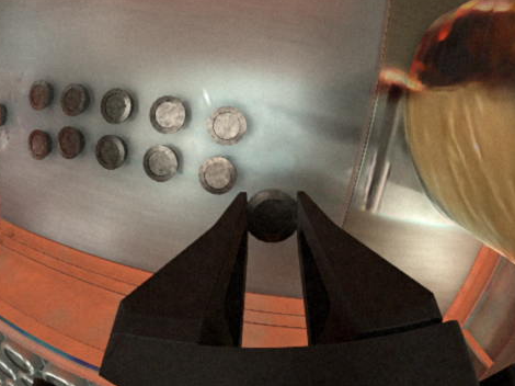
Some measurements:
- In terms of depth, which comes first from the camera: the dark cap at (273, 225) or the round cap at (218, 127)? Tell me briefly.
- The dark cap, it seems.
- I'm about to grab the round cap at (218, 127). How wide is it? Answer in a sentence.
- I'd put it at 0.023 m.
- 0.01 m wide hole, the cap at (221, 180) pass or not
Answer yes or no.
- no
